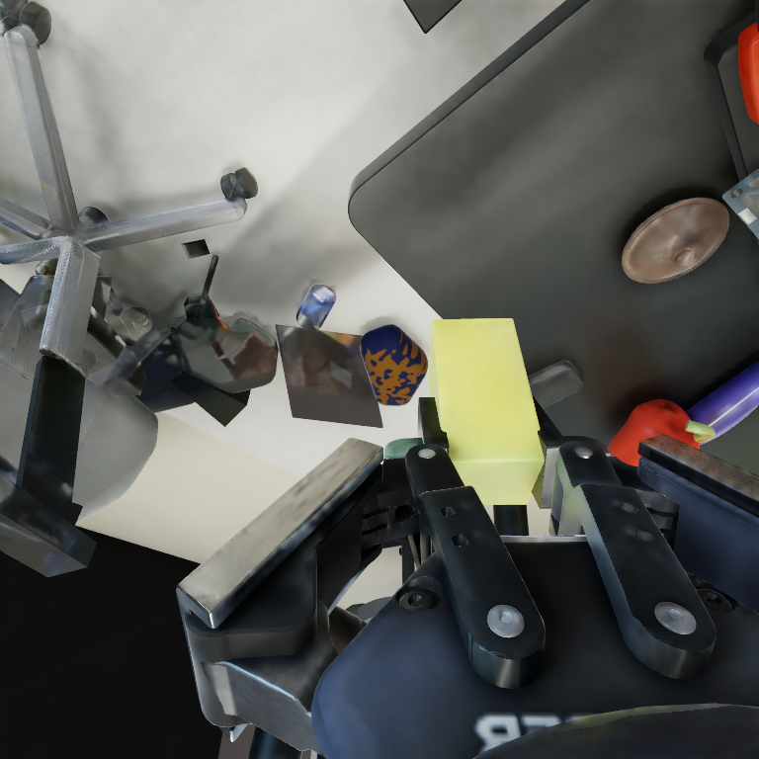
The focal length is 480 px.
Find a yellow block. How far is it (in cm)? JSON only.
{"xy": [473, 369], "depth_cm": 15.9}
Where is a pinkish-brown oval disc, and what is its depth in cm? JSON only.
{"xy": [650, 250], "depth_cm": 23.7}
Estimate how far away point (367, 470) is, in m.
0.114
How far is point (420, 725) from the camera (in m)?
0.064
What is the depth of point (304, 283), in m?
1.166
